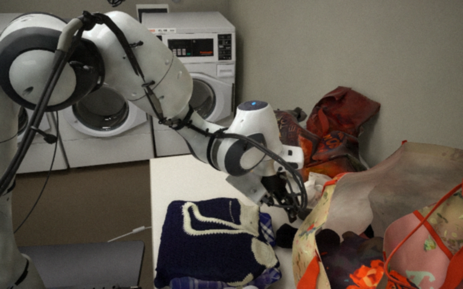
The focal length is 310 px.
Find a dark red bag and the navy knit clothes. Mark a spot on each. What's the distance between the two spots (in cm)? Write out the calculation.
Dark red bag: pixel (346, 101), depth ≈ 111.9 cm
Navy knit clothes: pixel (224, 245), depth ≈ 77.5 cm
Gap in the image plane ≈ 59.2 cm
Depth gap = 111.9 - 77.5 = 34.4 cm
Total distance = √(gap in the image plane² + depth gap²) = √(59.2² + 34.4²) = 68.5 cm
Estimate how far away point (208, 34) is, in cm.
233.0
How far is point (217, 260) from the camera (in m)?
0.742
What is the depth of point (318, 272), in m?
0.547
